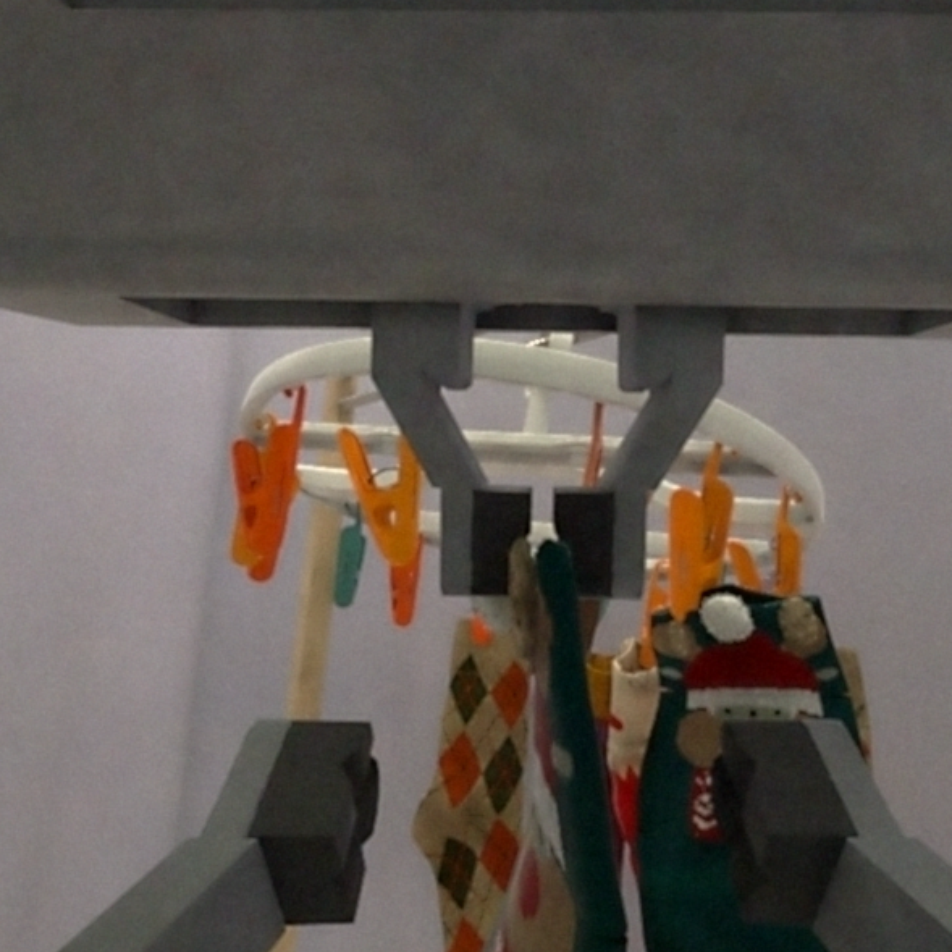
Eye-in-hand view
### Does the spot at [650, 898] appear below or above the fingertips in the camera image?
below

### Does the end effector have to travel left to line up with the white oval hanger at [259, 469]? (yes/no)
yes

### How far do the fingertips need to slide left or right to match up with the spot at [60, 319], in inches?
left by 3.5 inches

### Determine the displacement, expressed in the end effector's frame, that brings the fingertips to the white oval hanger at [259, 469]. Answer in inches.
left by 5.2 inches; down by 2.8 inches; forward by 8.3 inches

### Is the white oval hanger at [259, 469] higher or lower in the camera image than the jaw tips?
higher

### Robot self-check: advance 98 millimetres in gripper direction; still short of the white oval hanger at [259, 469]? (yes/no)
yes

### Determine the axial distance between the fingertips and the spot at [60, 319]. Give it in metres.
about 0.056 metres

